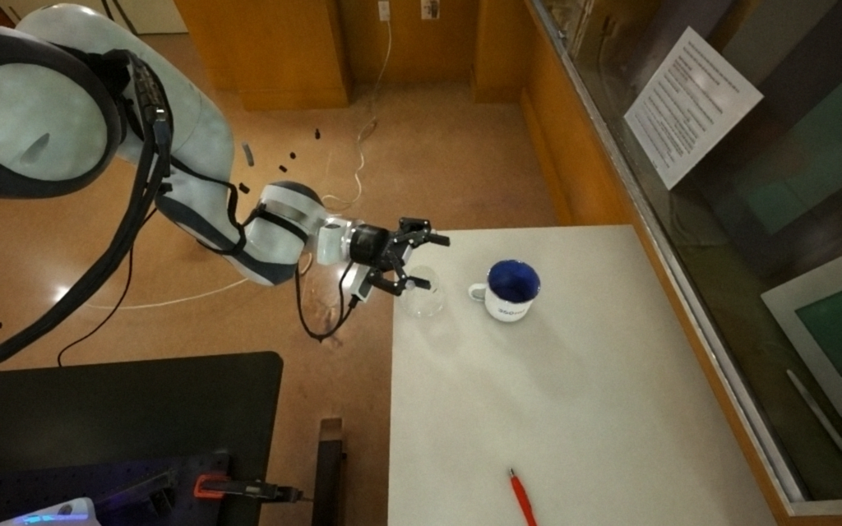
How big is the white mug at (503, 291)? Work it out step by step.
Physical span ≈ 11.8 cm
Endpoints: (488, 310), (527, 264)
Apparent span = √((527 - 488)² + (310 - 264)²) = 60 px
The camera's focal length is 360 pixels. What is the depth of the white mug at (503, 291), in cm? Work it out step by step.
Distance from the camera = focal length × physical span / apparent span = 360 × 11.8 / 60 = 70.8 cm
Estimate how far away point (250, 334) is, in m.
1.558
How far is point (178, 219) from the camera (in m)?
0.431
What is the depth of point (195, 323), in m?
1.594
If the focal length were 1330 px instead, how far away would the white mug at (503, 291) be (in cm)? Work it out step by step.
Distance from the camera = focal length × physical span / apparent span = 1330 × 11.8 / 60 = 261.6 cm
